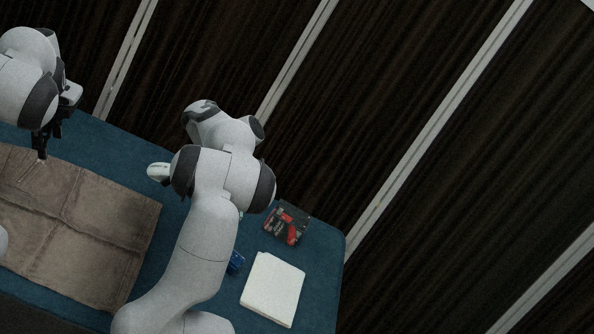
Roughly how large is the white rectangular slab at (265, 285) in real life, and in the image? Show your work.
Actual span ≈ 16.0 cm
Edge pixels: (247, 279), (298, 298)
Span in pixels = √((298 − 247)² + (298 − 279)²) = 54 px
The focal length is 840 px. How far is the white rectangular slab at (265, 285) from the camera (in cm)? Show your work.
Depth = focal length × actual span ÷ span in pixels = 840 × 16.0 ÷ 54 = 248.9 cm
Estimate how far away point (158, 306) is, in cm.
162.4
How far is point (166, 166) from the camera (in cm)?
230.1
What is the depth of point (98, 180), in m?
2.383
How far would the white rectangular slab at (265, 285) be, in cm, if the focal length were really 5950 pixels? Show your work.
Depth = focal length × actual span ÷ span in pixels = 5950 × 16.0 ÷ 54 = 1763.0 cm
